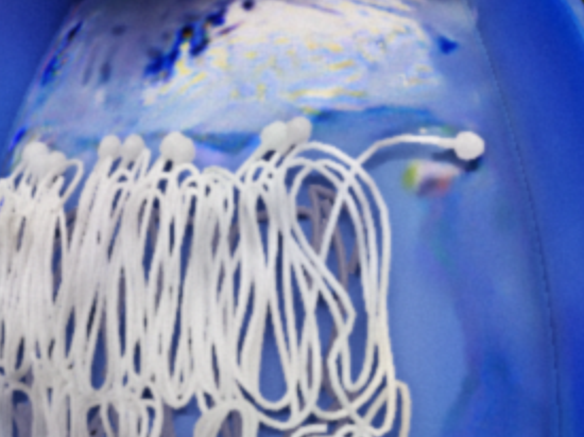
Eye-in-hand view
Give me the direct distance from the point at (419, 259) to the point at (221, 115). Answer in centimetres. Leave out the unit. Answer: 14
How far off is the point at (308, 323) from whoever took this picture, in centimetres? Leave out the unit. Answer: 16
From the camera, how far is the point at (187, 423), in centimetres? Leave out the unit. Answer: 16
Looking from the camera, how much further away is the point at (255, 66) than the looped white cords at (130, 287), in centimetres? Leave out the unit. Answer: 6
Determine whether the point at (315, 202) is positioned farther from the camera than the point at (221, 115). Yes or no? Answer: No
